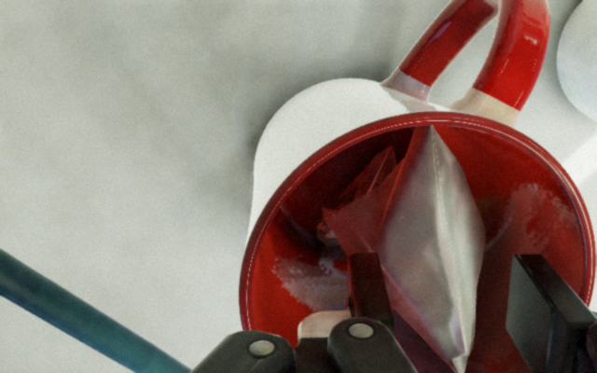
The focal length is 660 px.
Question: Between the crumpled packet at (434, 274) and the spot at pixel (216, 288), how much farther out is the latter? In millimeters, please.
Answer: 91

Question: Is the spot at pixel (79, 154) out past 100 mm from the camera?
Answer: Yes

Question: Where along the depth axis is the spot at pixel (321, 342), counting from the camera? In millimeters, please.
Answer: 129

